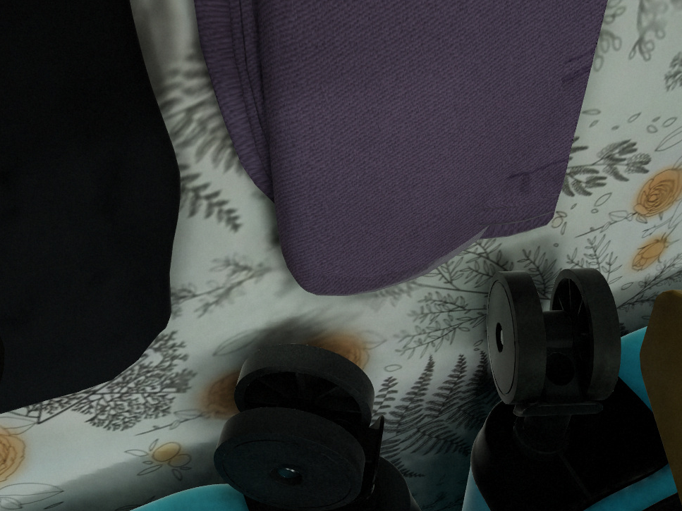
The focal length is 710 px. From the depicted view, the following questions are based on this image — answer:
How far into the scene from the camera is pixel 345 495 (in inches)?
10.70

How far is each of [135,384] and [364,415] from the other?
0.092 meters

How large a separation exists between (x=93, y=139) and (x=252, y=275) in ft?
0.299

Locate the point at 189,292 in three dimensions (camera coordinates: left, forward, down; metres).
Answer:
(0.056, 0.264, 0.014)

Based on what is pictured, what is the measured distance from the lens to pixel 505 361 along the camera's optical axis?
29.8 cm

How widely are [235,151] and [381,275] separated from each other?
7.7 centimetres

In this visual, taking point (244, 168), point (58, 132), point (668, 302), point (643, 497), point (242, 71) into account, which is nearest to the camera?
point (668, 302)

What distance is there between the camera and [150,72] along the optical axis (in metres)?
0.209

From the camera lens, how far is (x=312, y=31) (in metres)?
0.202

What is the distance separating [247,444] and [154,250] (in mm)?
80

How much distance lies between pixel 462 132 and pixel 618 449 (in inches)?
6.77

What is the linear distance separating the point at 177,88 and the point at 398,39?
6.8cm

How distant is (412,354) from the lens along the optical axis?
1.101ft

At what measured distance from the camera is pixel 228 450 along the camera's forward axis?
26.1 cm

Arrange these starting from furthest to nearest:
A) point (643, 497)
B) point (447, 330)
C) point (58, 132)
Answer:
point (447, 330) → point (643, 497) → point (58, 132)

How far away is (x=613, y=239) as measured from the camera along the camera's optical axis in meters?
0.340

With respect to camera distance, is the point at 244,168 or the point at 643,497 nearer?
the point at 244,168

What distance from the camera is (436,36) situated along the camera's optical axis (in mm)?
218

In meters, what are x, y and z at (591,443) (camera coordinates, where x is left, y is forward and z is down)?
(-0.113, 0.320, 0.085)

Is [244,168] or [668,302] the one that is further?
[244,168]

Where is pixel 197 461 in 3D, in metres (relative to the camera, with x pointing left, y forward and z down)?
(0.066, 0.325, 0.094)

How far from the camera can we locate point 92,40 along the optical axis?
0.180 metres

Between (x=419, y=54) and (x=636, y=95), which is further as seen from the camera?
(x=636, y=95)
